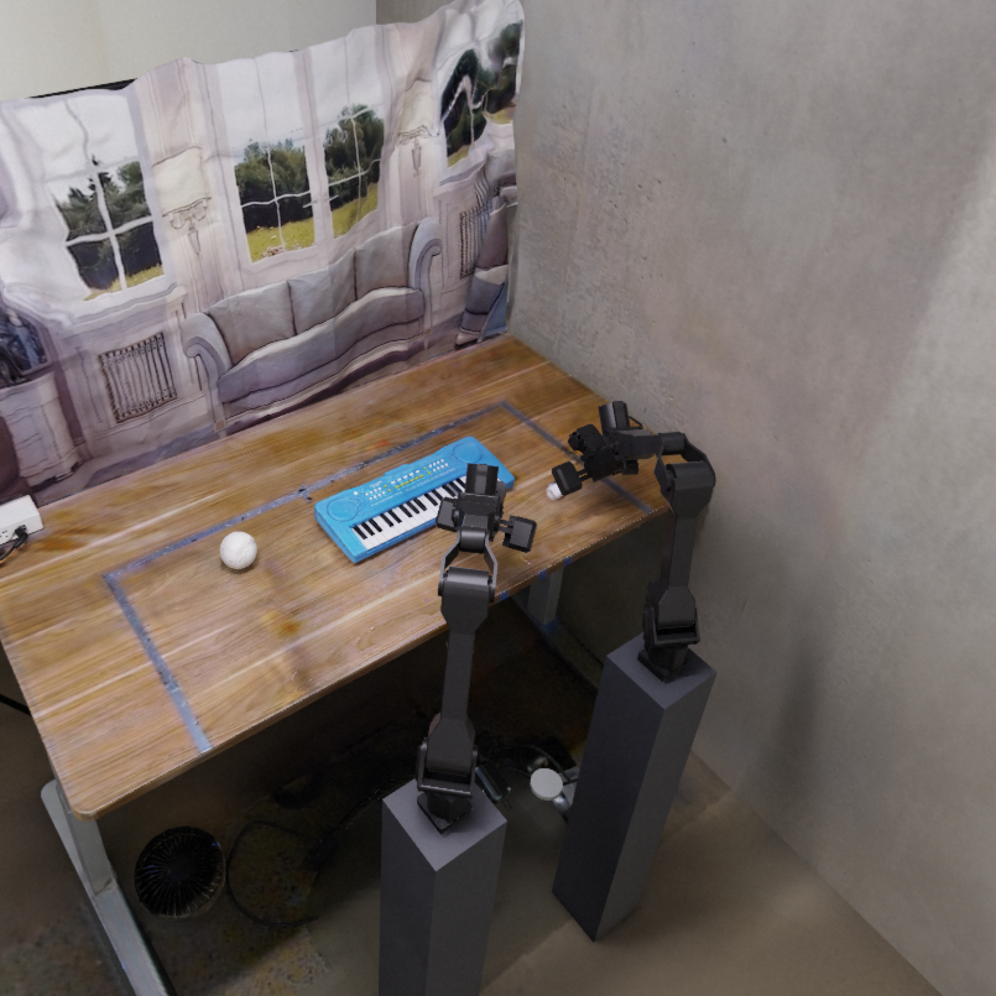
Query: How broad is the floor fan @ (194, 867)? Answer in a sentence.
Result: The breadth of the floor fan @ (194, 867) is about 0.7 feet.
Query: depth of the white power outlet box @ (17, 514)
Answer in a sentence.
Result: The white power outlet box @ (17, 514) lies at roughly 6.4 feet from the camera.
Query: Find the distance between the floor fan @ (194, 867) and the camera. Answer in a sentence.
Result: The camera depth at the floor fan @ (194, 867) is 7.2 feet.
